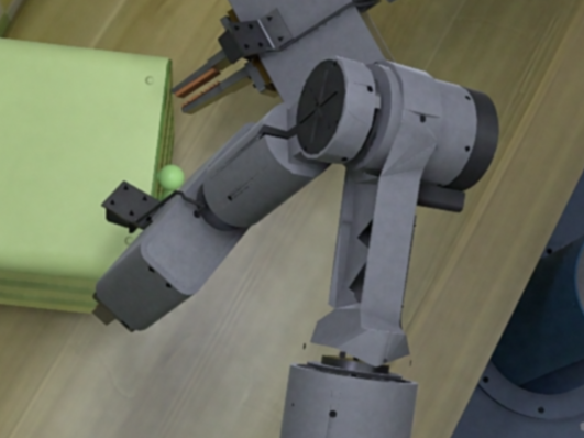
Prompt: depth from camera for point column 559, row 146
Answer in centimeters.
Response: 118.1

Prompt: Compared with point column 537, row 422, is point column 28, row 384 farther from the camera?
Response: Nope.

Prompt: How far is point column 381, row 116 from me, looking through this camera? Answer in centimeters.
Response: 60.9

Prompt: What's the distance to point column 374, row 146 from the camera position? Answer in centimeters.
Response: 60.9

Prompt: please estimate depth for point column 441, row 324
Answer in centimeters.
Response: 112.6

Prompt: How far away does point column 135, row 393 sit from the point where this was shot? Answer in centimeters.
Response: 108.3

